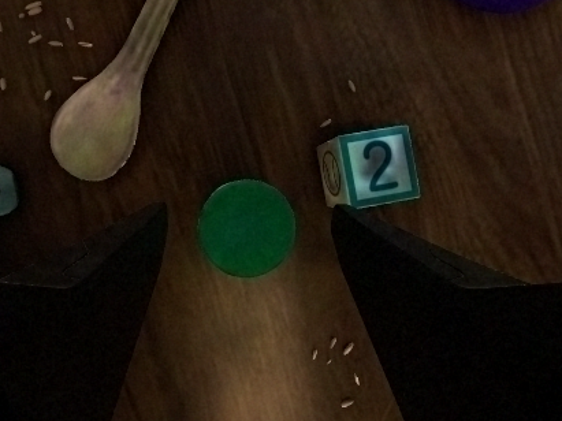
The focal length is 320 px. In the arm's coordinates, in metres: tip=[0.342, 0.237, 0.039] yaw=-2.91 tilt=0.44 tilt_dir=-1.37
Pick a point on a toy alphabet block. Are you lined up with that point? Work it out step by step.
Toy alphabet block: pixel (363, 172)
Where the gripper would land: (242, 210)
Gap right in the picture ~ 0.046 m
Gap up in the picture ~ 0.017 m
Picture right, in the arm's axes = (cos(yaw), sin(yaw)) = (cos(-2.91), sin(-2.91)) = (-0.973, -0.230)
Picture up, in the arm's axes = (-sin(yaw), cos(yaw)) = (0.230, -0.973)
Move = gap right * picture right + gap up * picture up = 0.046 * (-0.973, -0.230) + 0.017 * (0.230, -0.973) = (-0.041, -0.027) m
New position = tip + move = (0.342, 0.237) + (-0.041, -0.027) = (0.301, 0.210) m
Length of the move = sqrt((-0.041)**2 + (-0.027)**2) = 0.049 m
Lined up (within 0.02 m)? 0.049 >= 0.02, so no
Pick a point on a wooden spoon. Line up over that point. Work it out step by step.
Wooden spoon: pixel (79, 148)
Where the gripper would land: (242, 210)
Gap right in the picture ~ -0.076 m
Gap up in the picture ~ 0.027 m
Picture right, in the arm's axes = (cos(yaw), sin(yaw)) = (cos(-2.91), sin(-2.91)) = (-0.973, -0.230)
Picture up, in the arm's axes = (-sin(yaw), cos(yaw)) = (0.230, -0.973)
Move = gap right * picture right + gap up * picture up = -0.076 * (-0.973, -0.230) + 0.027 * (0.230, -0.973) = (0.080, -0.009) m
New position = tip + move = (0.342, 0.237) + (0.080, -0.009) = (0.422, 0.228) m
Length of the move = sqrt(0.080**2 + (-0.009)**2) = 0.081 m
Lined up before moving (within 0.02 m)? 0.081 >= 0.02, so no
